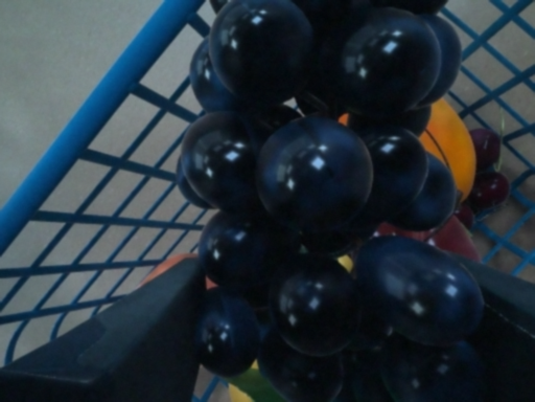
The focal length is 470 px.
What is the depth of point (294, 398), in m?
0.088
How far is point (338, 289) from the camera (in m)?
0.077
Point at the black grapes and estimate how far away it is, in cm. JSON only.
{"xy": [434, 306], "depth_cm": 7.4}
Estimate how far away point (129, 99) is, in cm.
33.7
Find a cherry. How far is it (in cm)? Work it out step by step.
Position in the image: (492, 193)
Edge pixels: (479, 172), (495, 206)
Apparent span = √((495 − 479)² + (206 − 172)²) = 38 px
Physical span ≈ 2.4 cm
Distance = focal length × physical span / apparent span = 470 × 2.4 / 38 = 29.7 cm
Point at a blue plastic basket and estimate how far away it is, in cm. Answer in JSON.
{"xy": [155, 32], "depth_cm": 15.5}
